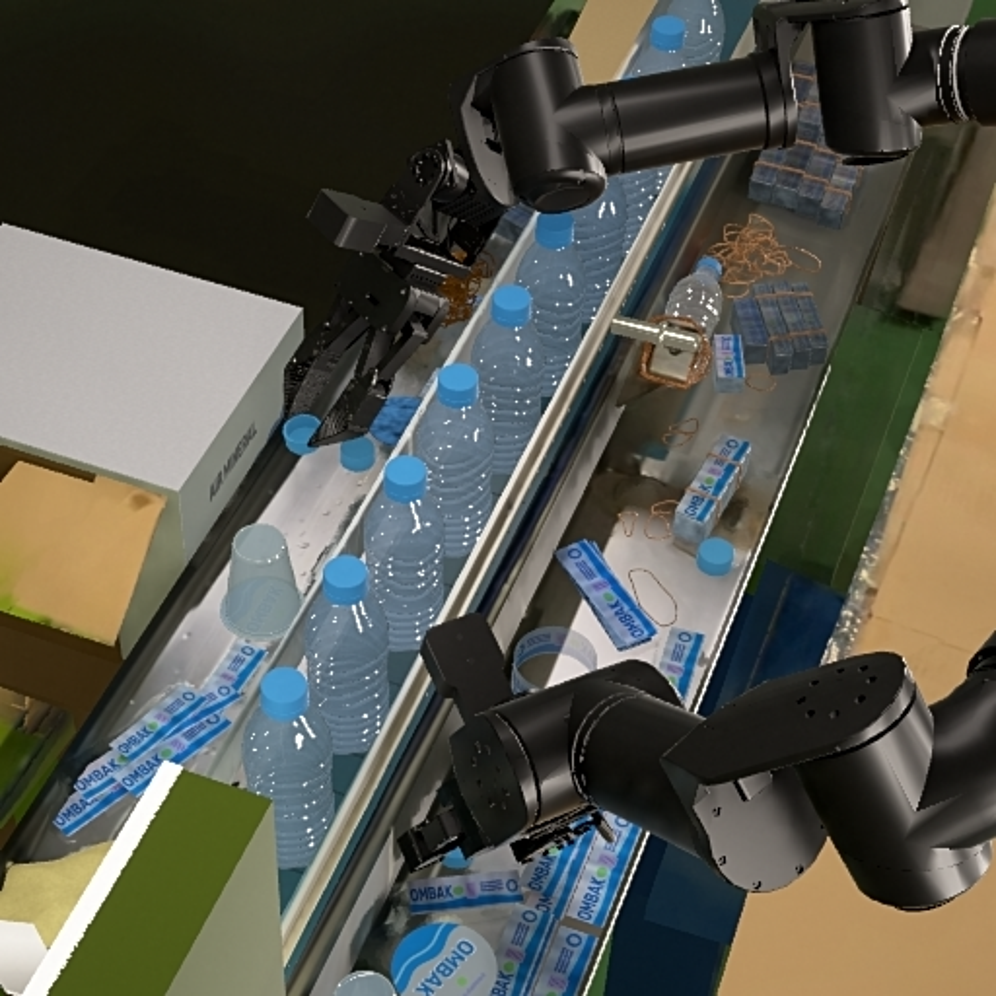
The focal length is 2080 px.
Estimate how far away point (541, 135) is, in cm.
163.9
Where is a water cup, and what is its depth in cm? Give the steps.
Pixel: (267, 588)
Opposite edges: (227, 576), (299, 589)
Apparent span = √((299 - 227)² + (589 - 576)²) = 73 px
Real span ≈ 6.4 cm
Depth = focal length × real span / apparent span = 2080 × 6.4 / 73 = 182.4 cm
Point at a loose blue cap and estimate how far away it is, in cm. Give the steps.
Pixel: (707, 561)
Opposite edges: (712, 575), (718, 538)
Apparent span = √((718 - 712)² + (575 - 538)²) = 37 px
Real span ≈ 3.4 cm
Depth = focal length × real span / apparent span = 2080 × 3.4 / 37 = 191.1 cm
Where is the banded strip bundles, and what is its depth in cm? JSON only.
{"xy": [763, 166], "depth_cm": 222.8}
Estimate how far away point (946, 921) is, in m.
1.755
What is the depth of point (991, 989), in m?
1.712
